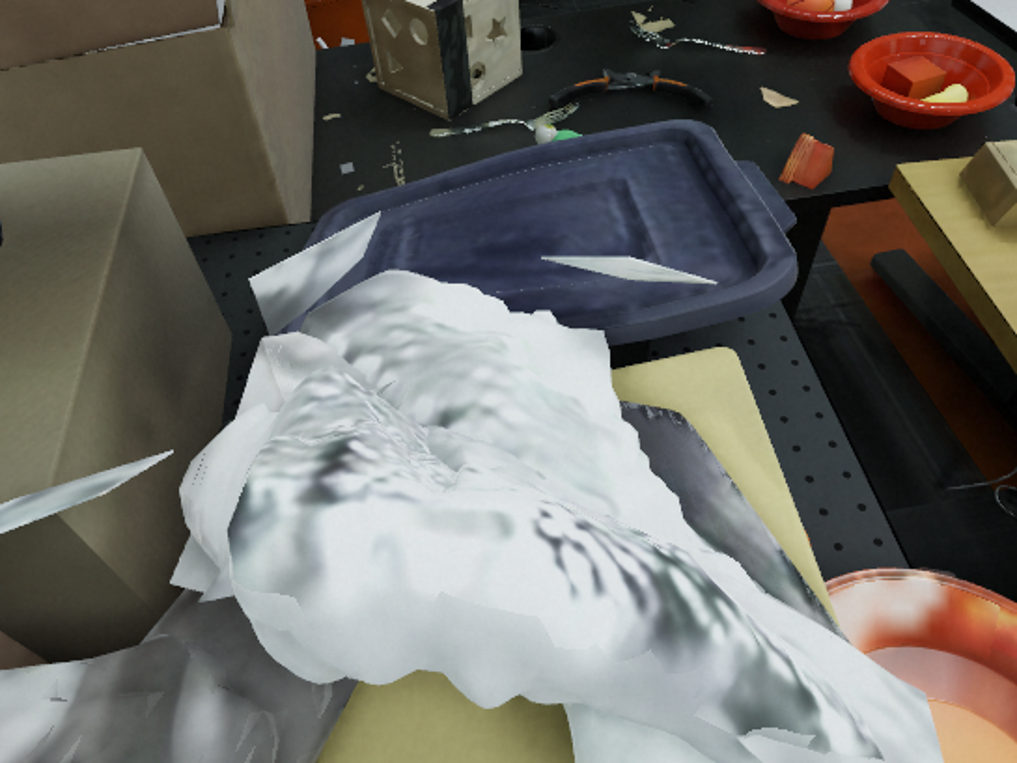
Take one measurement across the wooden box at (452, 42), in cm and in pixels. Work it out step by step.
True size ~ 19.5 cm
Opposite edges: (371, 46), (520, 40)
Size in the image = sqrt((520 - 371)**2 + (46 - 40)**2) = 149 px
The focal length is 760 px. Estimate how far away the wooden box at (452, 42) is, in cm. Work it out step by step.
Distance = focal length * true size / size in the image = 760 * 19.5 / 149 = 99.5 cm
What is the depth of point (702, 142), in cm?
63.3
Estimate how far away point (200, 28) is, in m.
0.600
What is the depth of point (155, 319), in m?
0.483
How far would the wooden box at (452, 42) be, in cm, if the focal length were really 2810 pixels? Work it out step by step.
Distance = focal length * true size / size in the image = 2810 * 19.5 / 149 = 367.8 cm
